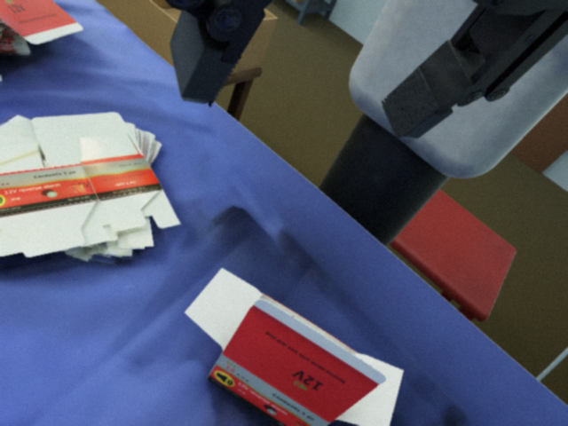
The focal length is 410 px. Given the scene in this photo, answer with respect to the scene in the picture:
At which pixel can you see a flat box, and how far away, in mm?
[39,208], 308 mm

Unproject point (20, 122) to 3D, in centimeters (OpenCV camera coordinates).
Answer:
(-24.2, -8.3, 37.6)

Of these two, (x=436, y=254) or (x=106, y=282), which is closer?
(x=106, y=282)

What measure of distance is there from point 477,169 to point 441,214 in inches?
28.08

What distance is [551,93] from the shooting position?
33.3cm

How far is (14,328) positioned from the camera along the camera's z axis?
266 mm

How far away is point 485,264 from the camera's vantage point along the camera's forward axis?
99.4 cm

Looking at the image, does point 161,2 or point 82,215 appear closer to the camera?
point 82,215

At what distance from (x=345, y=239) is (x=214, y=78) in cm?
35.9

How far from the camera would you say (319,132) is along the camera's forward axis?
6.475 ft

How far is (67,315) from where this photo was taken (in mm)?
283

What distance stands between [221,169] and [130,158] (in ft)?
0.315

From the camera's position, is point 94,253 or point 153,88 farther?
point 153,88

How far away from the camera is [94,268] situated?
0.313 meters

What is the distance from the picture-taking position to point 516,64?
0.397 feet

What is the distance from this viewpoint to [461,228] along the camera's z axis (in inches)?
41.66

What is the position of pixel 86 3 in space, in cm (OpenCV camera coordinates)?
(-26.4, -28.0, 54.6)

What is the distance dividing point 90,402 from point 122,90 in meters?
0.337
